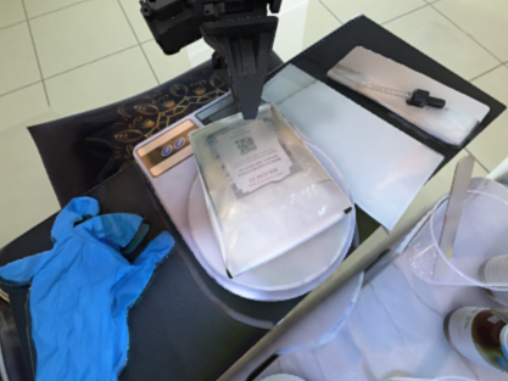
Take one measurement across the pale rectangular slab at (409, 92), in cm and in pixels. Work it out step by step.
True size ~ 17.2 cm
Edges: (345, 56), (474, 129)
Size in pixels = sqrt((474 - 345)**2 + (129 - 56)**2) = 148 px
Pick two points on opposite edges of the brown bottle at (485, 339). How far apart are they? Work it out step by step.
True size ~ 4.3 cm
Edges: (484, 366), (487, 308)
Size in pixels = sqrt((487 - 484)**2 + (366 - 308)**2) = 58 px
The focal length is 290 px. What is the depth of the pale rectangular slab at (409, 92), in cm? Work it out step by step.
Distance = focal length * true size / size in pixels = 290 * 17.2 / 148 = 33.7 cm
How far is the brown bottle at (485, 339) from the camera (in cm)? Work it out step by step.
Distance = focal length * true size / size in pixels = 290 * 4.3 / 58 = 21.5 cm
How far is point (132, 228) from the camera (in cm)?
28.7
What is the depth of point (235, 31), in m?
0.22
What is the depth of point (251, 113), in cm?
24.5
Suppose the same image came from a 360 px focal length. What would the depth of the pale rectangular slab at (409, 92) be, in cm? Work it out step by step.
Distance = focal length * true size / size in pixels = 360 * 17.2 / 148 = 41.8 cm
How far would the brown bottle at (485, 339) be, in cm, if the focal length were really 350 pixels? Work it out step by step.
Distance = focal length * true size / size in pixels = 350 * 4.3 / 58 = 25.9 cm
